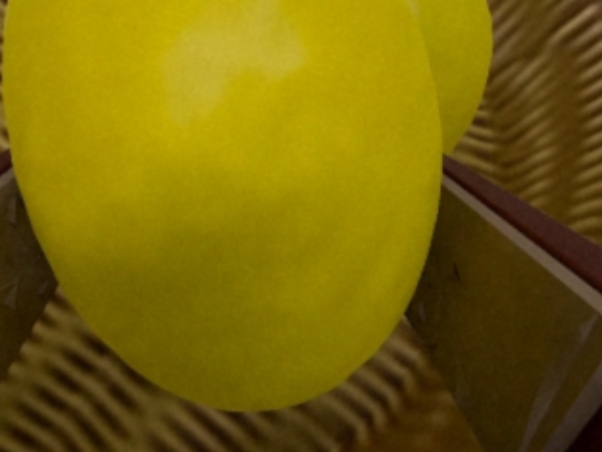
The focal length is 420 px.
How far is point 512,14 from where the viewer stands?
158 mm

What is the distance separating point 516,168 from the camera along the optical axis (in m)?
0.143

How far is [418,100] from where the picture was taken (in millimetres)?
46

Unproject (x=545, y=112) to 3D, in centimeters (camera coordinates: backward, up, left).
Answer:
(-14.4, 3.4, -6.9)

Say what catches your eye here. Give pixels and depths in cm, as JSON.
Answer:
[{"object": "yellow lemon", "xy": [204, 104], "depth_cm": 3.5}]

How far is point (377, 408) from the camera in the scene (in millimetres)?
109

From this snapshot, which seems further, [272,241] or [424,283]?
[424,283]

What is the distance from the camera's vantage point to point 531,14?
6.07 inches

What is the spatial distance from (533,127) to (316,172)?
12.7 centimetres

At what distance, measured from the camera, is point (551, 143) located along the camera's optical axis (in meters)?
0.139

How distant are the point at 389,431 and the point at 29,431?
0.083 m

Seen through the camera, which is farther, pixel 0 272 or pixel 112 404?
pixel 112 404

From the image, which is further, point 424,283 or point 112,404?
point 112,404

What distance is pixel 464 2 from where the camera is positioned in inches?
3.69

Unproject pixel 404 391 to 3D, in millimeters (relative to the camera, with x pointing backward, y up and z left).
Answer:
(-110, -40, -23)

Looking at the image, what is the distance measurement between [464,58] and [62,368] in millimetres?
115

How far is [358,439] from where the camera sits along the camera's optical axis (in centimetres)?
10.3

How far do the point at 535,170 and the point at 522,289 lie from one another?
10.4 centimetres
